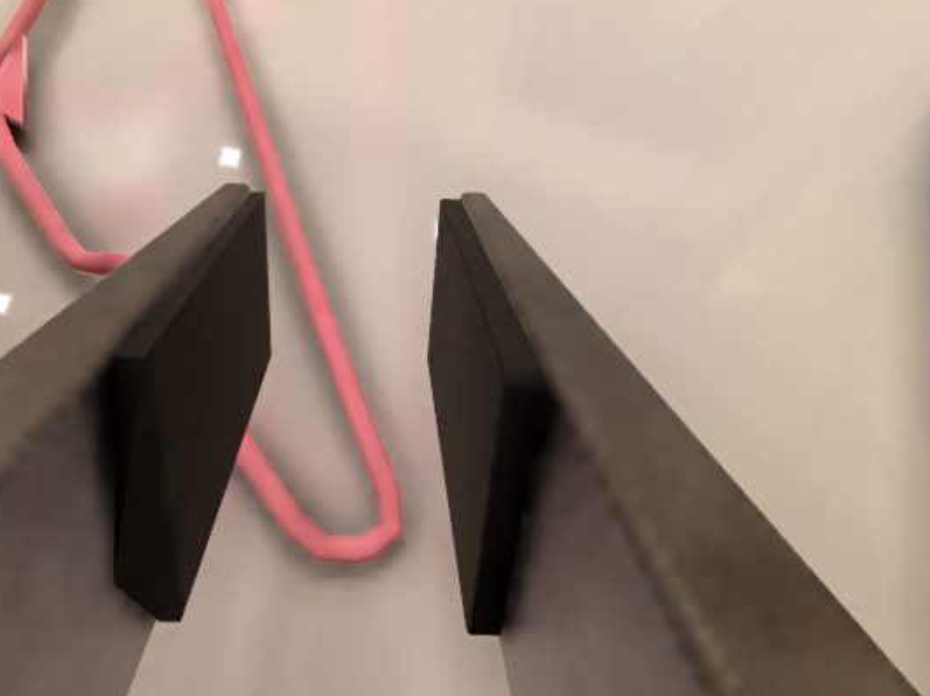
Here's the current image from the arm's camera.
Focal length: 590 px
Determine the axial distance between the fingertips and the spot at pixel (634, 171). I need it in cm. A rough figure will do.
8

The spot at pixel (634, 171): lateral and vertical shift needed to align the TCP in cm? A rough figure will do. Use signs: + is right and down.
+7, +0

